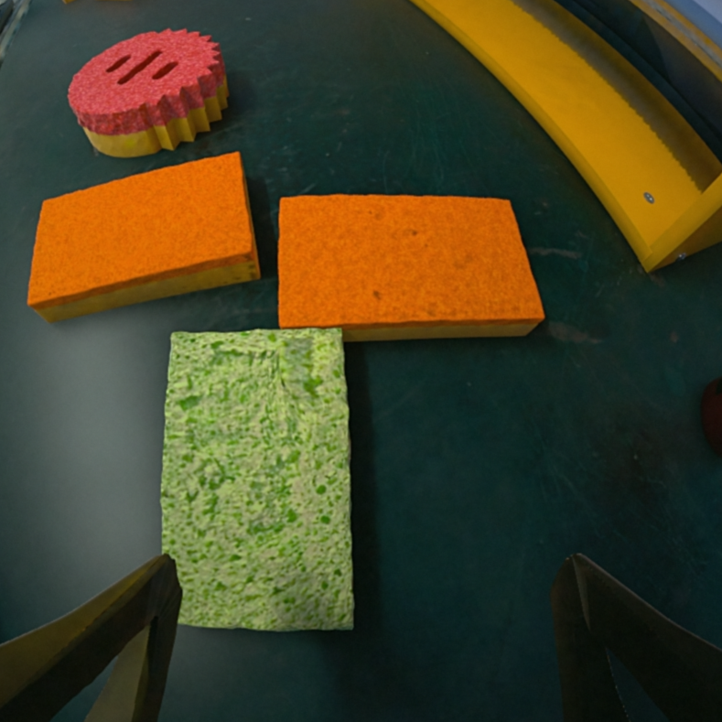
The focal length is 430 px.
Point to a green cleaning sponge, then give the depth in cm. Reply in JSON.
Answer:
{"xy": [262, 386], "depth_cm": 15.7}

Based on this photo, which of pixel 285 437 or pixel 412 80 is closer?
pixel 285 437

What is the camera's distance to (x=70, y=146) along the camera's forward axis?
0.21 metres

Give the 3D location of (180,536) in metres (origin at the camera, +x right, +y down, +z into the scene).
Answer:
(-0.063, 0.063, 0.135)

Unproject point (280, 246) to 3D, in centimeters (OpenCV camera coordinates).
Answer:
(-3.4, -4.9, 17.8)

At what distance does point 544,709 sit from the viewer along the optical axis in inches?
5.47

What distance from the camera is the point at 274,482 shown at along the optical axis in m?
0.15

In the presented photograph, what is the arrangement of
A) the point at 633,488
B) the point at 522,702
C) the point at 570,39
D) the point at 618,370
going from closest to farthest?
1. the point at 522,702
2. the point at 633,488
3. the point at 618,370
4. the point at 570,39

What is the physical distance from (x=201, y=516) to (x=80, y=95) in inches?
9.70

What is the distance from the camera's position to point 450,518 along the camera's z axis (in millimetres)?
167

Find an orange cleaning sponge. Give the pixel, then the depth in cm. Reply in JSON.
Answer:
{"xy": [188, 243], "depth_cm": 17.4}

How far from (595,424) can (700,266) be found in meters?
0.17

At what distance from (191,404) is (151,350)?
0.04 meters

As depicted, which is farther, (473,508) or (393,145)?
(393,145)

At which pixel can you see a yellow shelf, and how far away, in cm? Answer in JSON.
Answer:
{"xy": [672, 220], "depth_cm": 22.7}

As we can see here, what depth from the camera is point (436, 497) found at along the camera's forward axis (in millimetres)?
169

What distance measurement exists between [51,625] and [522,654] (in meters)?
0.18

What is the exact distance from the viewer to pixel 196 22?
0.28 m

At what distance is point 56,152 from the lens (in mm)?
213

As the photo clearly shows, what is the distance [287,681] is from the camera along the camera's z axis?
0.450ft

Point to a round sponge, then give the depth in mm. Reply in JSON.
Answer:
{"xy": [154, 105], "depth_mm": 184}
